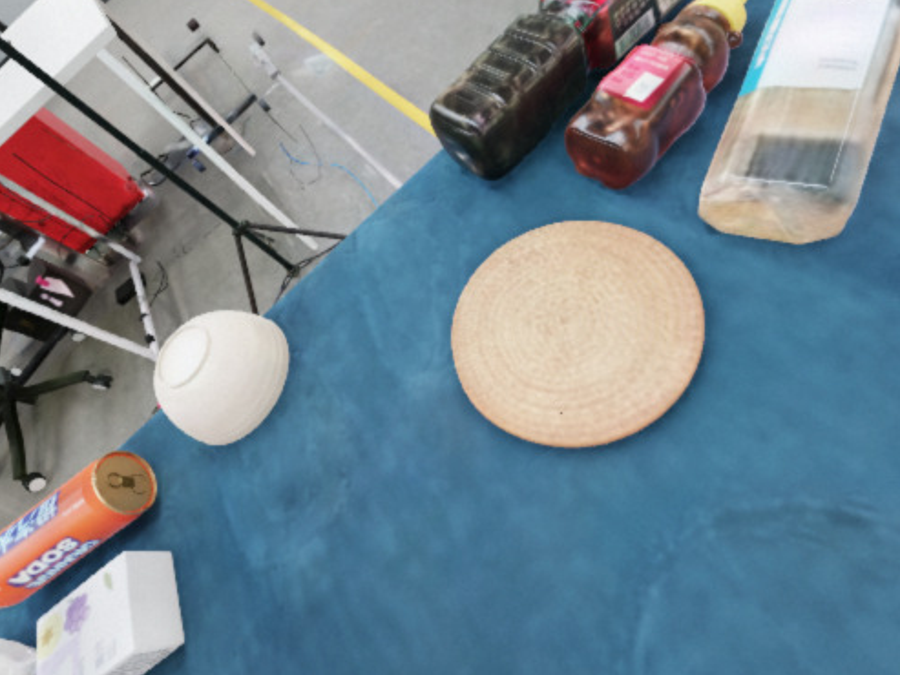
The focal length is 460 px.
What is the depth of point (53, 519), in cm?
34.4
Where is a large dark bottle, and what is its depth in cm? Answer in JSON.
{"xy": [588, 11], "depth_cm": 33.7}
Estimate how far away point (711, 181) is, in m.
0.257
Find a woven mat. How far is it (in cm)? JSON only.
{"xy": [557, 332], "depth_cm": 29.1}
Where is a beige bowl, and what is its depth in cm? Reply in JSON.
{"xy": [196, 378], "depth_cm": 34.6}
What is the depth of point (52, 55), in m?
1.103
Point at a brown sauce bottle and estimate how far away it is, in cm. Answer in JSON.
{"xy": [612, 132], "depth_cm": 29.5}
